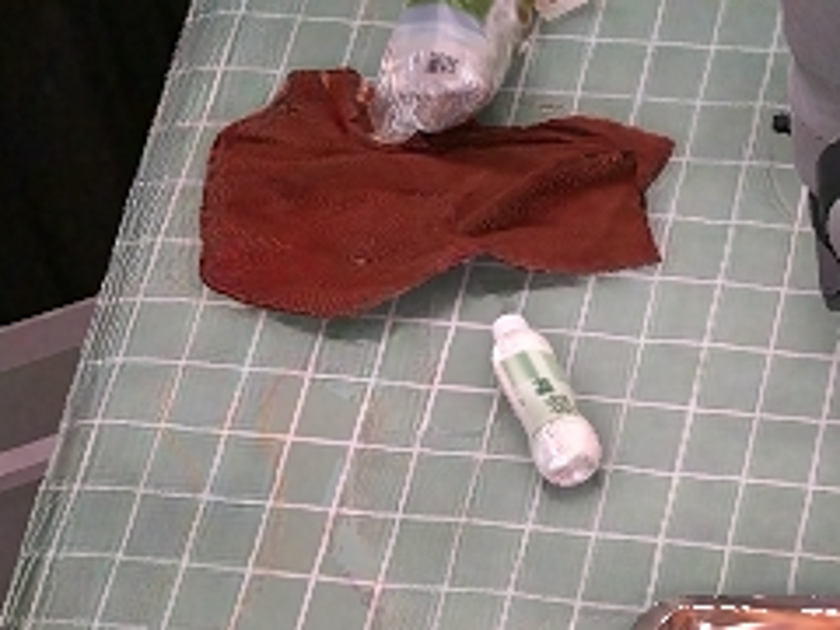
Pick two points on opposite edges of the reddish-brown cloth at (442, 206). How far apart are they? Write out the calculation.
Physical size: about 28.2 cm
Edge pixels: (206, 177), (650, 232)
Size in the image = sqrt((650 - 206)^2 + (232 - 177)^2) = 447 px
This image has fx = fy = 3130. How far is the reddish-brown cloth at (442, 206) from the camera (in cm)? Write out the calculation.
Distance = focal length * physical size / size in the image = 3130 * 28.2 / 447 = 197.5 cm
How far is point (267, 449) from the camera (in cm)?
182.5
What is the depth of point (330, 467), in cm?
181.4
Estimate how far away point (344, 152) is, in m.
1.914
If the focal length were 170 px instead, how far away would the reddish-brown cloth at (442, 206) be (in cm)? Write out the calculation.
Distance = focal length * physical size / size in the image = 170 * 28.2 / 447 = 10.7 cm
